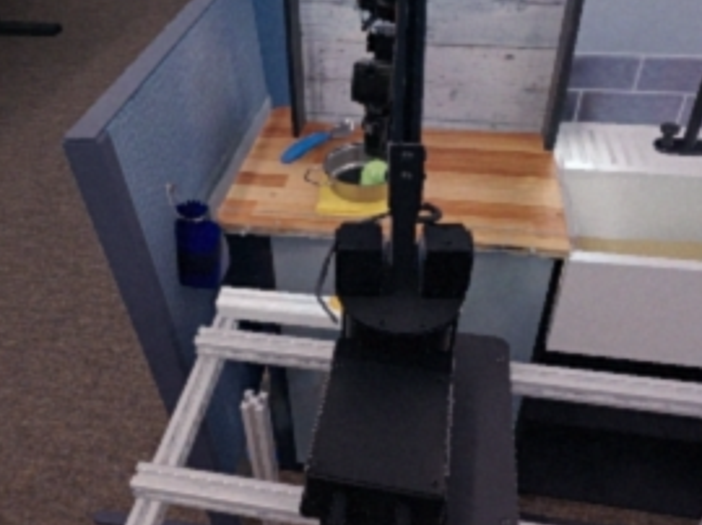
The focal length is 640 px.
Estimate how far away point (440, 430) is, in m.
0.426
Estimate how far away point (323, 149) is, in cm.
86.0
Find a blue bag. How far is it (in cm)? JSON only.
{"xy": [193, 256], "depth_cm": 71.3}
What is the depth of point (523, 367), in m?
0.553
